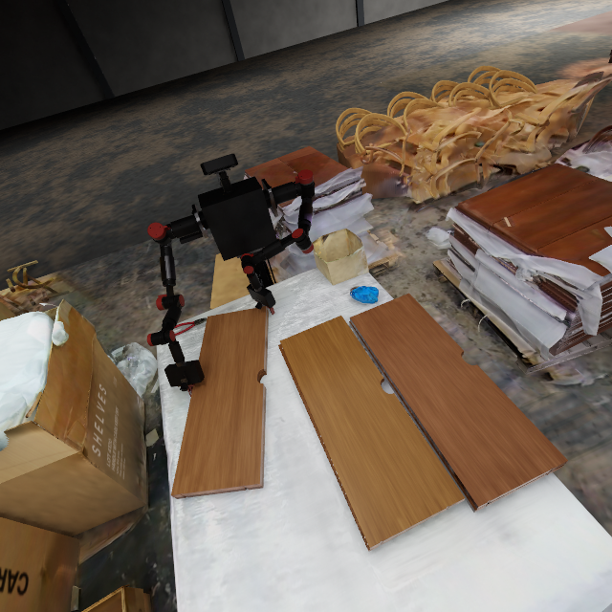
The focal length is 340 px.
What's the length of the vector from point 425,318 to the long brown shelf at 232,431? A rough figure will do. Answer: 0.9m
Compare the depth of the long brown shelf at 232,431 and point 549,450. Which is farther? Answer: the long brown shelf at 232,431
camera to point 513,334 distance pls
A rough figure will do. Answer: 2.2m
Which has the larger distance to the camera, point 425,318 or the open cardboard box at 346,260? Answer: the open cardboard box at 346,260
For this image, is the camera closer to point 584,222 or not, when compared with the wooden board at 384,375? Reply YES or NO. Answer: NO
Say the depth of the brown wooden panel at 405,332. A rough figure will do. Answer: 1.5m
